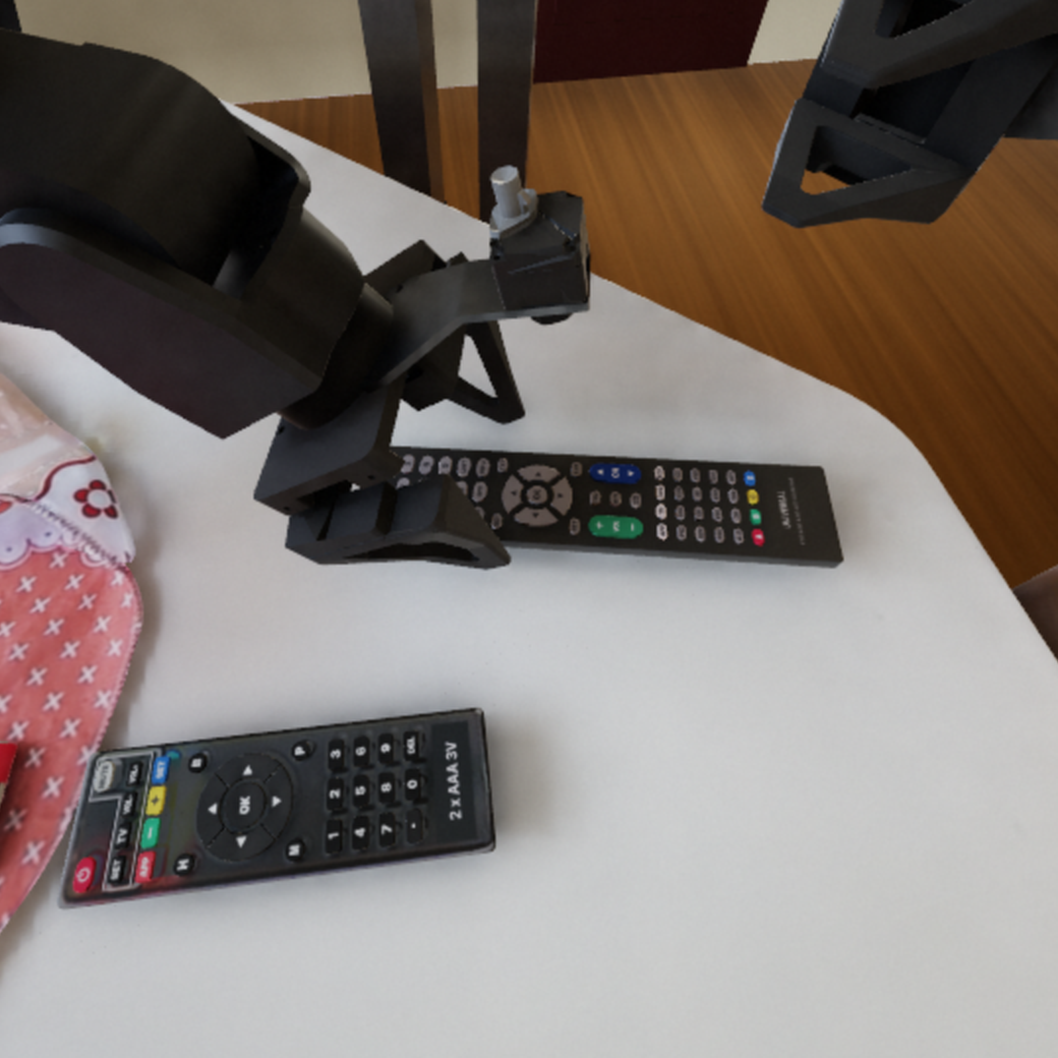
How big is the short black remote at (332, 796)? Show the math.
Real span: about 14.3 cm
Endpoints: (72, 831), (489, 776)
Span in the image = sqrt((489 - 72)^2 + (831 - 776)^2) = 421 px
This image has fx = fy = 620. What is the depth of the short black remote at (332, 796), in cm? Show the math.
Distance from the camera = focal length * real span / span in the image = 620 * 14.3 / 421 = 21.1 cm
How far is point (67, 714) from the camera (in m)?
0.249
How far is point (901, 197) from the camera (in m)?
0.207
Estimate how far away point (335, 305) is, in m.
0.189
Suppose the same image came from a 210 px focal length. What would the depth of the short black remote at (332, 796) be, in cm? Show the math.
Distance from the camera = focal length * real span / span in the image = 210 * 14.3 / 421 = 7.1 cm
